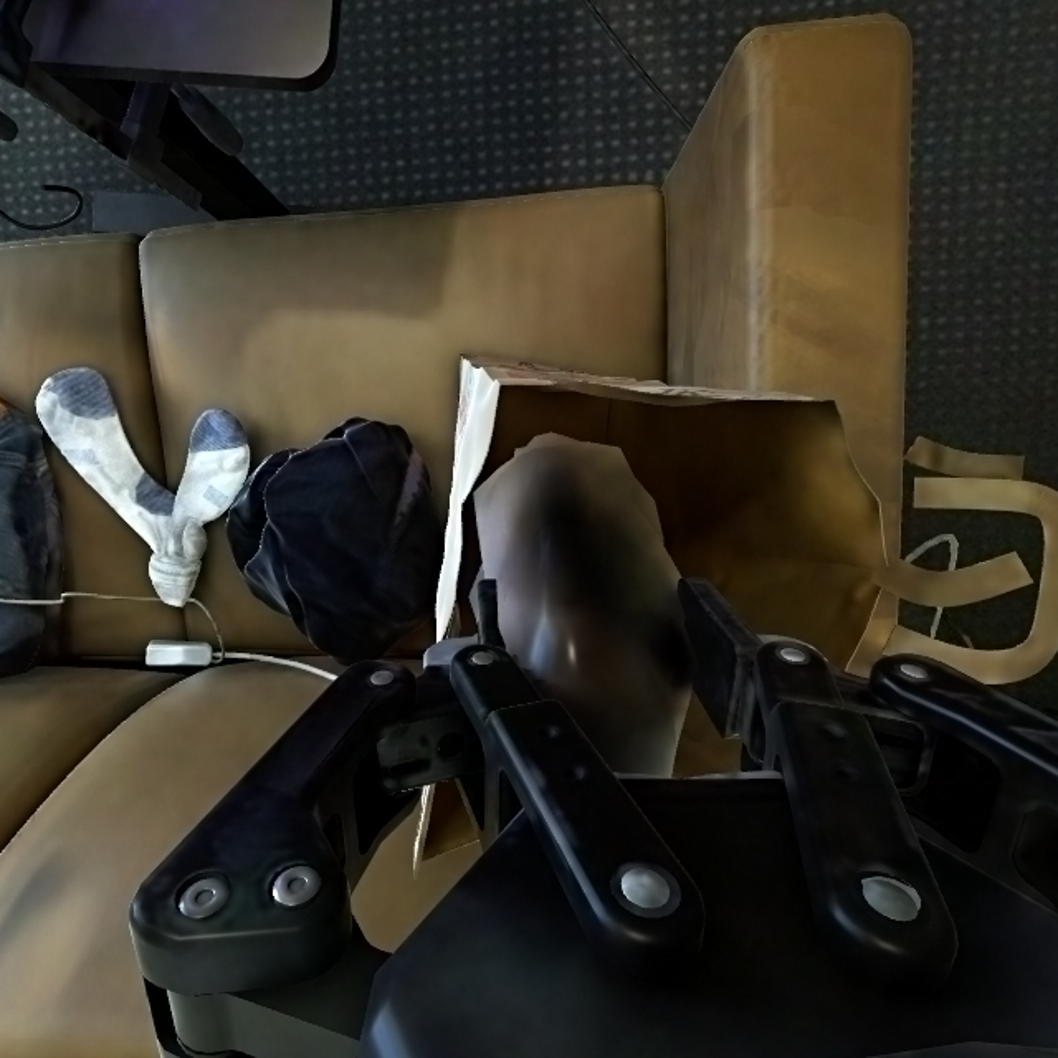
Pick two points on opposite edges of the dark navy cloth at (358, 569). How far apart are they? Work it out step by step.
True size ≈ 24.0 cm
Edge pixels: (297, 448), (395, 643)
Apparent size = sqrt((395 - 297)^2 + (643 - 448)^2) = 218 px
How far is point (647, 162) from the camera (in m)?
1.090
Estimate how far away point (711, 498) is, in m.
0.495
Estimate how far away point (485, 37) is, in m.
1.093
